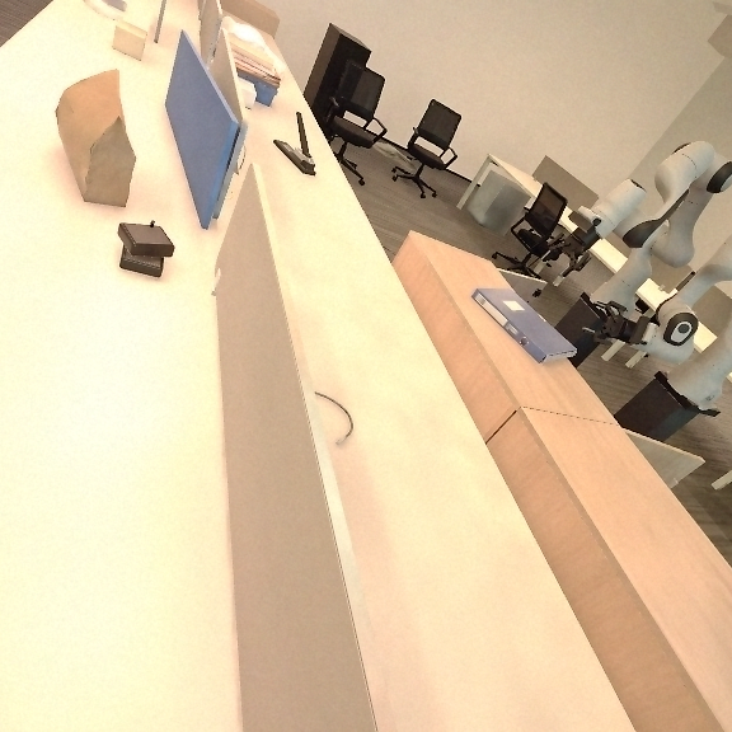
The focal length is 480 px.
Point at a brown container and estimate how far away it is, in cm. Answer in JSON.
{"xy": [90, 125], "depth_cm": 116.4}
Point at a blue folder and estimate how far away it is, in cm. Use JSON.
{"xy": [534, 329], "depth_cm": 155.1}
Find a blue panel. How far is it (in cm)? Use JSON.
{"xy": [202, 146], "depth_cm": 145.6}
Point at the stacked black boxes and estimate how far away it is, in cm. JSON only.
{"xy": [142, 238], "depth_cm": 110.8}
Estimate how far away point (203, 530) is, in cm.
74.7
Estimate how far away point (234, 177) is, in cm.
178.5
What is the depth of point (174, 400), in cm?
90.3
